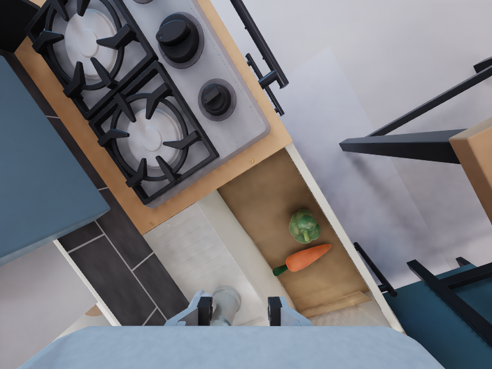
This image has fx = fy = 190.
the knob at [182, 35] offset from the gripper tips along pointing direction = 3.6 cm
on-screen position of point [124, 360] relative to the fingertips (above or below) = below
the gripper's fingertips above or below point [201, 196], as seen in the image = below
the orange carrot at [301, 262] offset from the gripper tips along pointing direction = 18.4 cm
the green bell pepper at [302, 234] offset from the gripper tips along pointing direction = 14.6 cm
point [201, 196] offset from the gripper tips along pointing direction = 10.9 cm
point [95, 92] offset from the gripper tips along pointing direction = 9.0 cm
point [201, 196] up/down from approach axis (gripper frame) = up: 8.8 cm
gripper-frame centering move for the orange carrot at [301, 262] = right: 10.7 cm, down: 3.7 cm
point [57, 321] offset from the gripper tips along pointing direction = 1.8 cm
